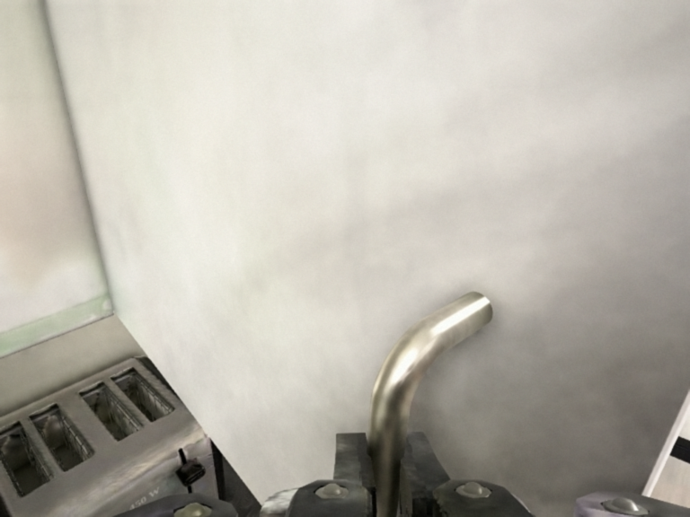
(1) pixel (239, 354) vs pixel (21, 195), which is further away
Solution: pixel (21, 195)
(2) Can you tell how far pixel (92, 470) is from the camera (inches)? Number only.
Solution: 22.5
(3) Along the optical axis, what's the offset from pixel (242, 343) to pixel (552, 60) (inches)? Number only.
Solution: -5.2
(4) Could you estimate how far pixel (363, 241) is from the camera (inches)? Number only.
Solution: 4.8
